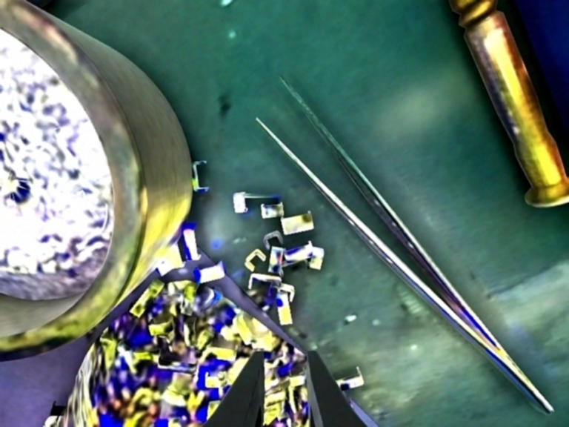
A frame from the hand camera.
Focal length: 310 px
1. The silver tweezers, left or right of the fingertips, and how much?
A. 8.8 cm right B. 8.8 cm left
A
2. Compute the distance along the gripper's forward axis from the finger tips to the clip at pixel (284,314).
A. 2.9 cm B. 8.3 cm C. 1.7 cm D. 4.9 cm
A
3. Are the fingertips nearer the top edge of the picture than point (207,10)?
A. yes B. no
B
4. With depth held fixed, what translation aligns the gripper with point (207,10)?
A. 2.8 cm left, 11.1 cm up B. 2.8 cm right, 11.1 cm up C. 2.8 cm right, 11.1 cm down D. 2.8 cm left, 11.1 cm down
A
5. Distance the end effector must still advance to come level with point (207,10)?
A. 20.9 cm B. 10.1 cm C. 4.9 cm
C
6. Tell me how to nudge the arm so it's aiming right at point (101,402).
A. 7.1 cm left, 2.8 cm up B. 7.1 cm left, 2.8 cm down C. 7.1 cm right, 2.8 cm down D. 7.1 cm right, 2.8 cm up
B
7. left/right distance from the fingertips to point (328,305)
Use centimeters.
1.9 cm right.
